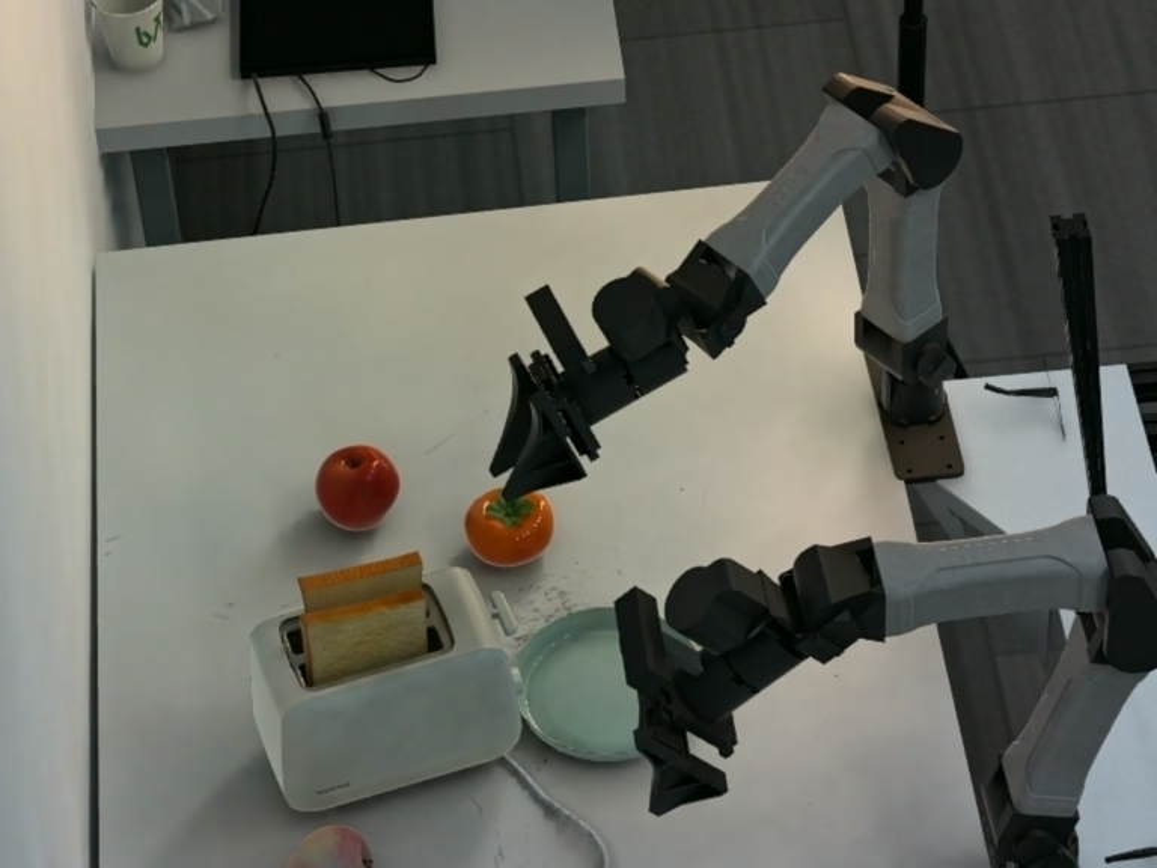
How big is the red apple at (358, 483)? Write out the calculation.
Physical span ≈ 8.4 cm
Edge pixels: (326, 516), (387, 456)
Apparent span = √((387 - 326)² + (516 - 456)²) = 86 px
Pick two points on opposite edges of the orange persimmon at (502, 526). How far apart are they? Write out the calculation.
Physical span ≈ 8.7 cm
Edge pixels: (464, 526), (554, 526)
Apparent span = 554 - 464 = 90 px
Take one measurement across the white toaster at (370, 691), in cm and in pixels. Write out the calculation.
Physical span ≈ 24.6 cm
Edge pixels: (256, 724), (506, 652)
Apparent span = √((506 - 256)² + (724 - 652)²) = 260 px
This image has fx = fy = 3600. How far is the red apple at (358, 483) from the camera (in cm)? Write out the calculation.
Distance from the camera = focal length · physical span / apparent span = 3600 · 8.4 / 86 = 351.6 cm
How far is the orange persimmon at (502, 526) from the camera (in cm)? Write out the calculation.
Distance from the camera = focal length · physical span / apparent span = 3600 · 8.7 / 90 = 348.0 cm
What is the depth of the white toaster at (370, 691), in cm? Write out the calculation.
Distance from the camera = focal length · physical span / apparent span = 3600 · 24.6 / 260 = 340.6 cm
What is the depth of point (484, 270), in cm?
380.9
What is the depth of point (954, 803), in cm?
326.6
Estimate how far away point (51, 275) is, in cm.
347.2
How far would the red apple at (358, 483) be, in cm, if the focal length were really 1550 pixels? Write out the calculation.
Distance from the camera = focal length · physical span / apparent span = 1550 · 8.4 / 86 = 151.4 cm
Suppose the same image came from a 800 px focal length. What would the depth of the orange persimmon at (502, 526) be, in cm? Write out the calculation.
Distance from the camera = focal length · physical span / apparent span = 800 · 8.7 / 90 = 77.3 cm
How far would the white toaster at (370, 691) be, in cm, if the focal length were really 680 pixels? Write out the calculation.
Distance from the camera = focal length · physical span / apparent span = 680 · 24.6 / 260 = 64.3 cm
